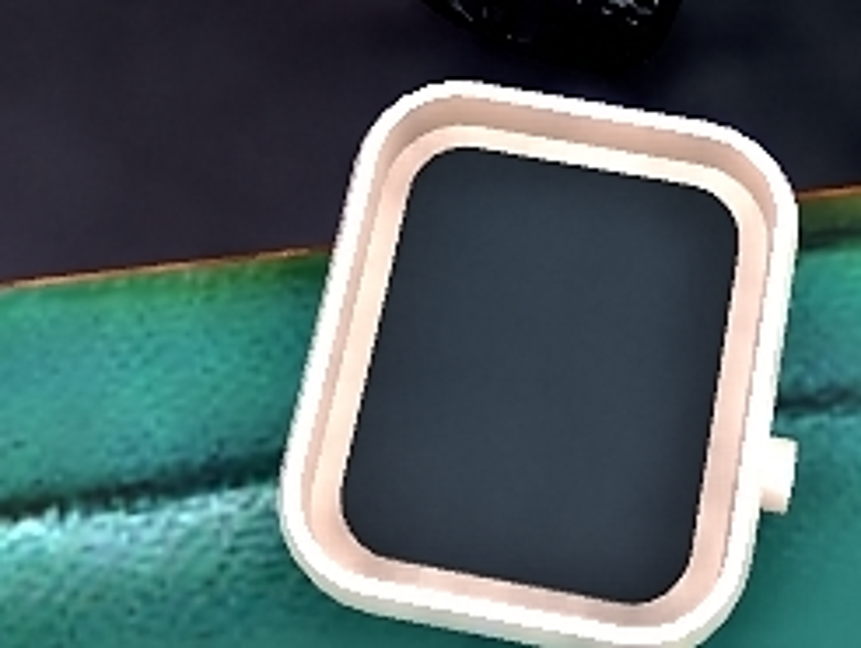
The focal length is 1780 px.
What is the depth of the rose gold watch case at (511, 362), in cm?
14.5
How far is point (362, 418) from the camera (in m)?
0.147
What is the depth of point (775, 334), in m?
0.144
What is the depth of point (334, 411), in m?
0.149
